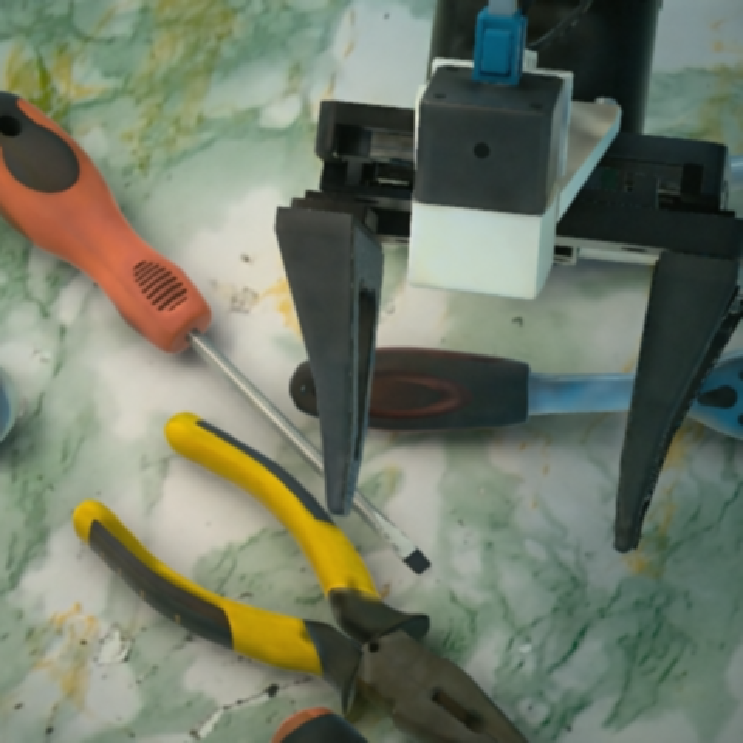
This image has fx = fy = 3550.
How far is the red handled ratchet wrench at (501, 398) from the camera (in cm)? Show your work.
Actual size ≈ 2.0 cm
Opposite edges: (501, 357), (501, 426)
Size in pixels = 426 − 357 = 69 px
Depth = focal length × actual size ÷ size in pixels = 3550 × 2.0 ÷ 69 = 102.9 cm
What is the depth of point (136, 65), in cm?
109.7
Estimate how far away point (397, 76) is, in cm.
109.2
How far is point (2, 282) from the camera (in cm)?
105.3
